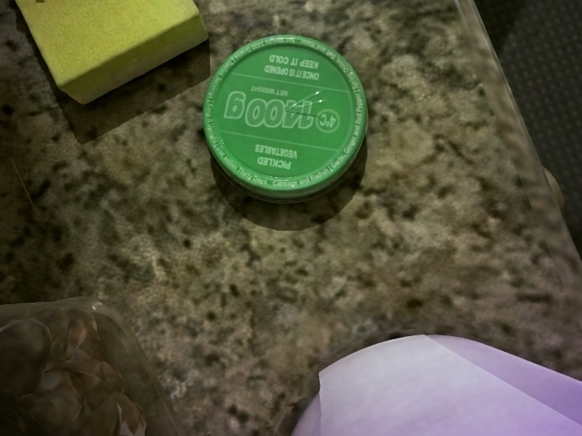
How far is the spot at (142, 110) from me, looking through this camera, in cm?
22.2 cm
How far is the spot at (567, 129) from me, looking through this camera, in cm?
118.8 cm
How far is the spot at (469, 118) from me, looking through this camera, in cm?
21.5 cm
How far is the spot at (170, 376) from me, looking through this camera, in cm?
20.5 cm
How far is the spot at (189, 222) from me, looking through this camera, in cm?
21.4 cm
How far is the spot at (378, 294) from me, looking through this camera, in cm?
20.6 cm
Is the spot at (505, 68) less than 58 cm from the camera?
no
